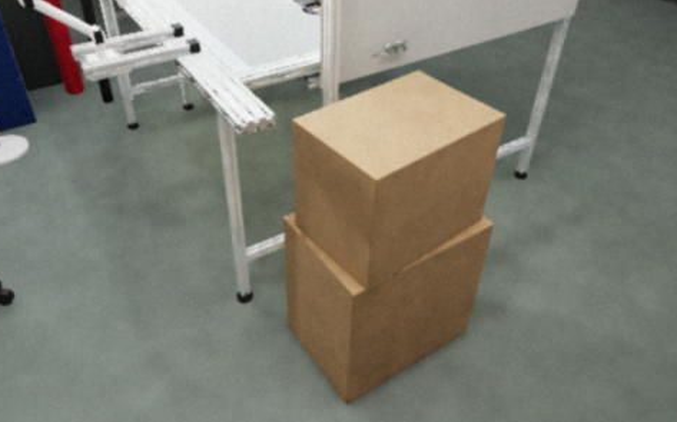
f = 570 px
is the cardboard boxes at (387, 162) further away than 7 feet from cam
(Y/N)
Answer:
N
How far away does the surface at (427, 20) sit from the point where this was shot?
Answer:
5.2 feet
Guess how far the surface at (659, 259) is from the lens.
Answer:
6.7 feet
